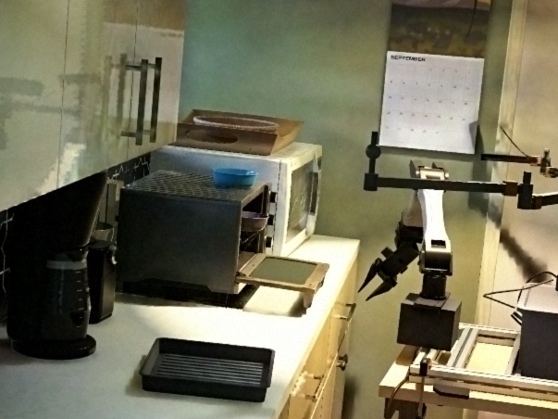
camera to the toaster oven at 175,230 distance pls
Measure in m. Round it.
3.1
How far does the camera sit from the blue bowl at 245,177 (m)? Round it.
3.2
Less than 1.4m from the camera: is that where the black kitchen appliance at 31,237 is?
no
